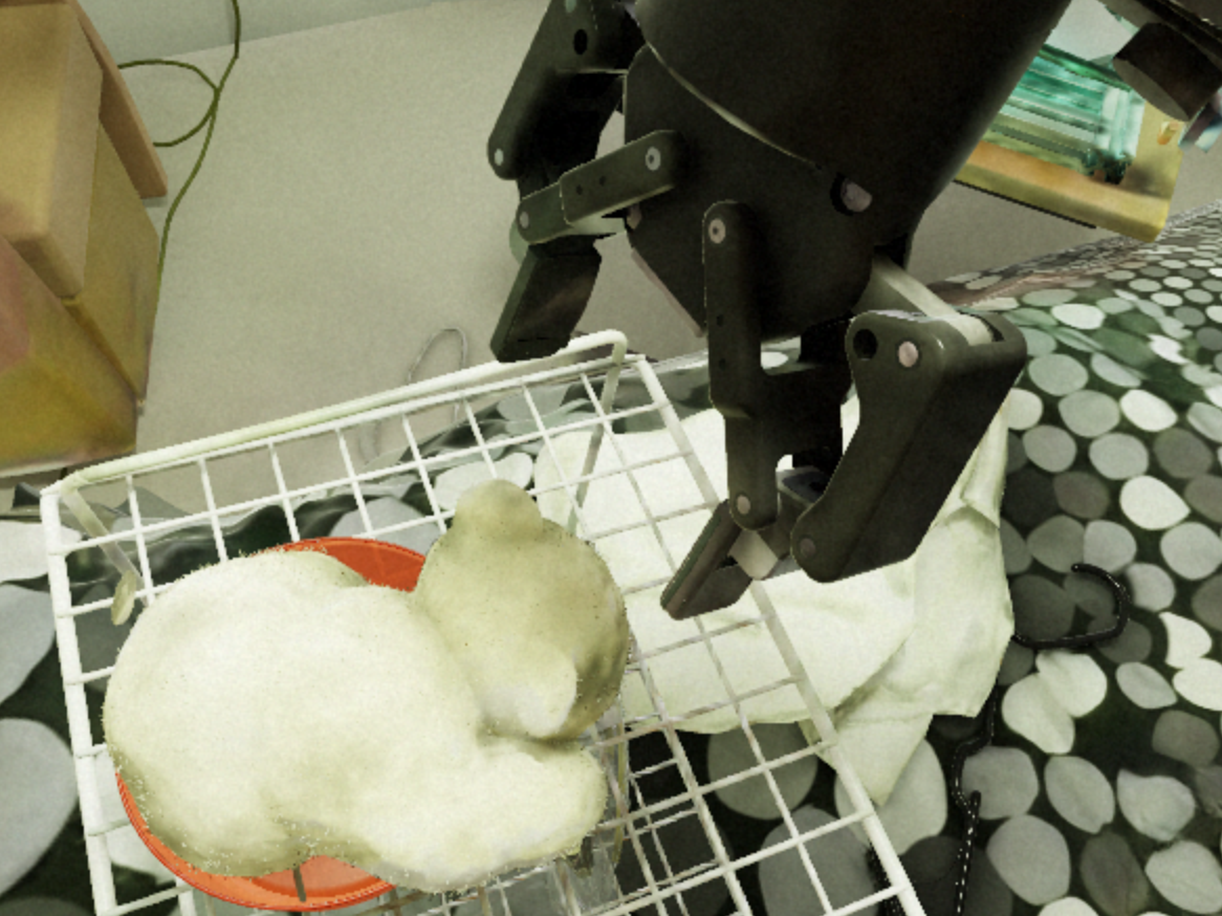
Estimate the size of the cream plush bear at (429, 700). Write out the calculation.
Physical span: about 14.2 cm
Opposite edges: (127, 790), (630, 641)
Span in the image = sqrt((630 - 127)^2 + (790 - 641)^2) = 525 px
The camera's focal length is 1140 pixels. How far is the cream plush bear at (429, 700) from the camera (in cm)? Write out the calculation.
Distance from the camera = focal length * physical span / span in the image = 1140 * 14.2 / 525 = 30.8 cm
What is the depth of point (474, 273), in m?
1.931
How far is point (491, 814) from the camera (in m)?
0.311
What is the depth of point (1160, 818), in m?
0.757
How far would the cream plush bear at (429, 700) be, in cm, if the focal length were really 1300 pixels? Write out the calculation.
Distance from the camera = focal length * physical span / span in the image = 1300 * 14.2 / 525 = 35.2 cm
